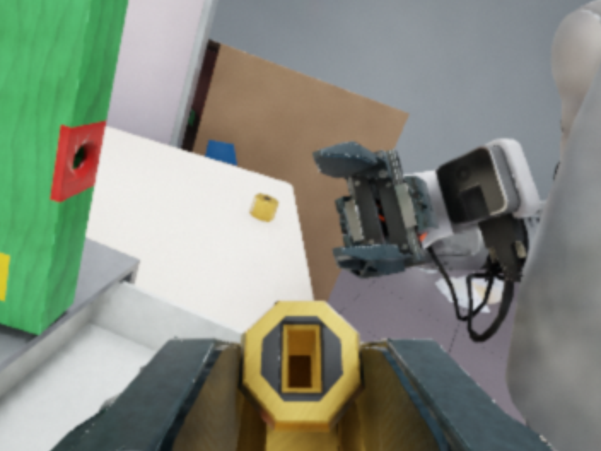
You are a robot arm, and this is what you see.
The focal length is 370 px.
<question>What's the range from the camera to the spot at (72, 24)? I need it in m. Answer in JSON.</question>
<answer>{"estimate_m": 0.094}</answer>
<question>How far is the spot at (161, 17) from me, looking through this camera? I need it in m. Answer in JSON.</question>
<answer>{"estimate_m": 0.559}</answer>
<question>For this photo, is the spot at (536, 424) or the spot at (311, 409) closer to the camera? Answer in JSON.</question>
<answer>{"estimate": "spot at (311, 409)"}</answer>
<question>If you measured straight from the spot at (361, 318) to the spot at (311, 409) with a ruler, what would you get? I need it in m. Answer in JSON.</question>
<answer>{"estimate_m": 1.780}</answer>
